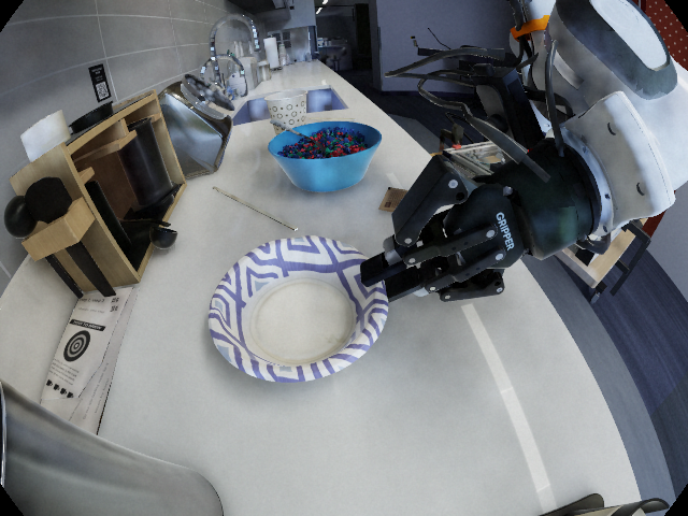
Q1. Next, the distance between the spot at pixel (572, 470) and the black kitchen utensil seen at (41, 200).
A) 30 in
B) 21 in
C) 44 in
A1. B

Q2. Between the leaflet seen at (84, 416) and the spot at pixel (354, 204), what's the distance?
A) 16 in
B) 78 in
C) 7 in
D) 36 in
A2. A

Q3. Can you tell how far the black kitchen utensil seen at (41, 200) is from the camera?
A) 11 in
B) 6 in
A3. B

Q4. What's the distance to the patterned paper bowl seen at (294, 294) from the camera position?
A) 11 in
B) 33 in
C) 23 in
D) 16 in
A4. A

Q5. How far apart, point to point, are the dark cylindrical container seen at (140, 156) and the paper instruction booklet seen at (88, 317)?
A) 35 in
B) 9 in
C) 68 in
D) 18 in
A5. B

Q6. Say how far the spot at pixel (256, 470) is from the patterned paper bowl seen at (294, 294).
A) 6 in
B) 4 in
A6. A

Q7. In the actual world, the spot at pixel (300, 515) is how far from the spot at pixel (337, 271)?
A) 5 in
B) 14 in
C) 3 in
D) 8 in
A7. D

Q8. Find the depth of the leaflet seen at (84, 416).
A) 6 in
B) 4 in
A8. A

